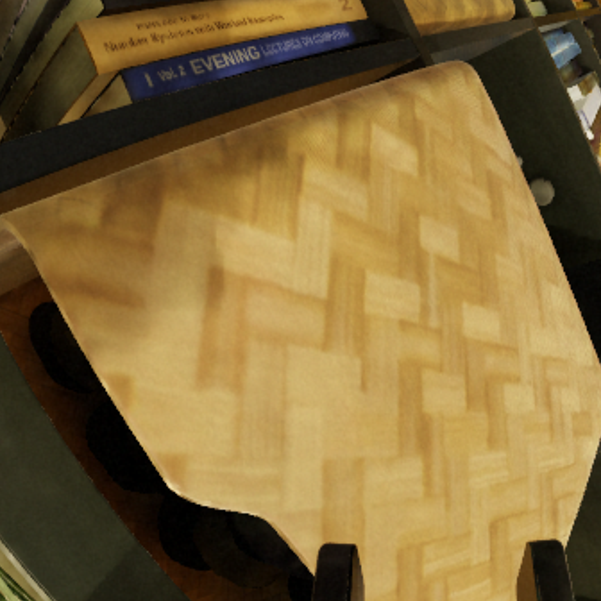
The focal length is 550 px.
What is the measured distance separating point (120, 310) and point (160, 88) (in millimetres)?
138

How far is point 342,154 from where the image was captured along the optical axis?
0.229 metres

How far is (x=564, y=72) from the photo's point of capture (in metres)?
0.774

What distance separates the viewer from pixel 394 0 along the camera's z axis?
360 mm

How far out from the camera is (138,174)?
0.558ft

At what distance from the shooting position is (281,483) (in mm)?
176

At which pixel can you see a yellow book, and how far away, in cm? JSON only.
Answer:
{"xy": [104, 45], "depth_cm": 22.8}

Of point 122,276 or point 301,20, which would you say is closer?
point 122,276

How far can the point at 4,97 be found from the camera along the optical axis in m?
0.324

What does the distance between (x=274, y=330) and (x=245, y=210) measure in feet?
0.137

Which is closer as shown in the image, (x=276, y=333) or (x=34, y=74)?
(x=276, y=333)

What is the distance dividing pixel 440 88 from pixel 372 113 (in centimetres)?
8.2

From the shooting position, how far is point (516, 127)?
68.3 cm

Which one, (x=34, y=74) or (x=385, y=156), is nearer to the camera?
(x=385, y=156)

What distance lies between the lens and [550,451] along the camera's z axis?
0.305 metres

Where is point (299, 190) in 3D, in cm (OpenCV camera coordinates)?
(-0.1, -4.2, 20.8)

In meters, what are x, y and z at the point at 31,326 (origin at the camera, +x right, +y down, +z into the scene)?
(-0.215, 0.030, 0.411)

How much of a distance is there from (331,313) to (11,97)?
0.886 feet
